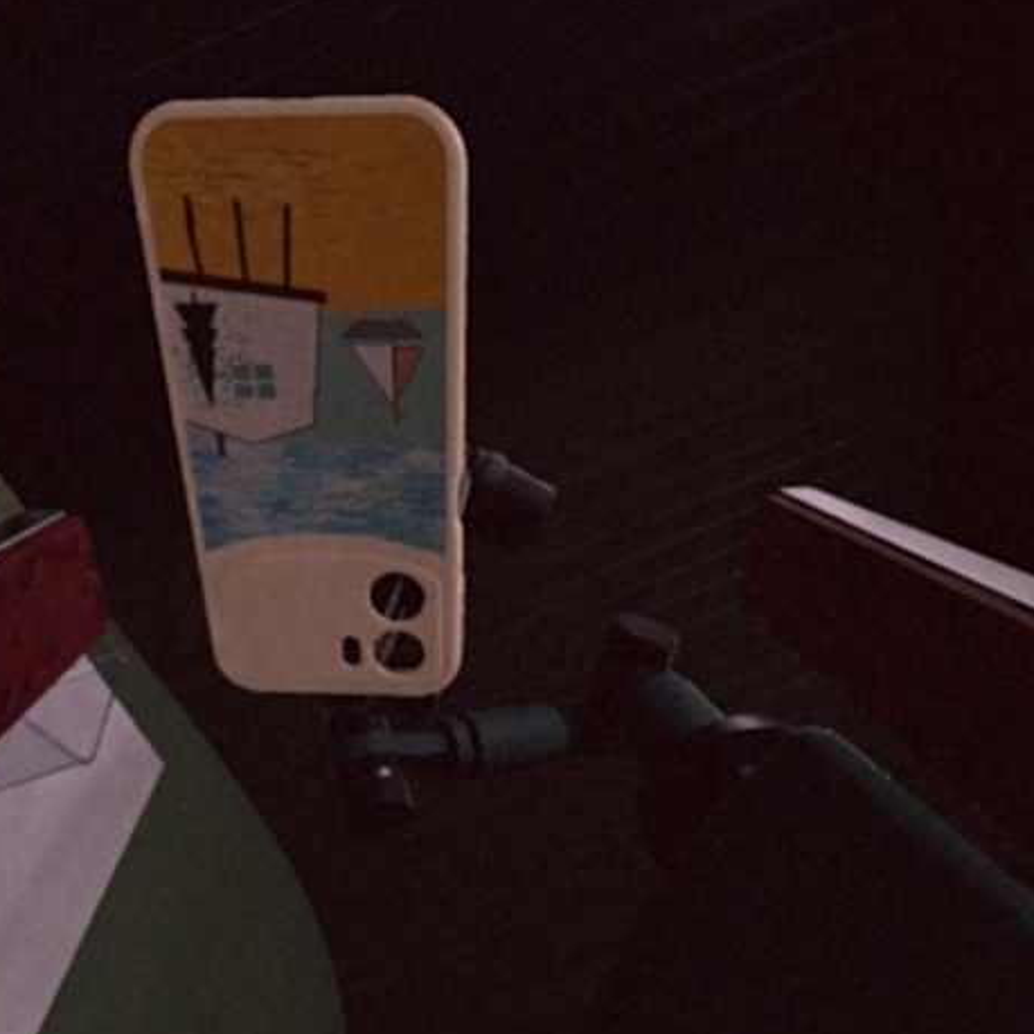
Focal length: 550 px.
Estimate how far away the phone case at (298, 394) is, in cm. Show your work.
True size ≈ 16.1 cm
Endpoints: (298, 99), (298, 691)
Apparent size = 691 - 99 = 592 px
Depth = focal length * true size / apparent size = 550 * 16.1 / 592 = 15.0 cm
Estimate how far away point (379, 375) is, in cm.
14.6
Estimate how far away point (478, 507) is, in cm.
43.3
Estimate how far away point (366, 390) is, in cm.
14.8
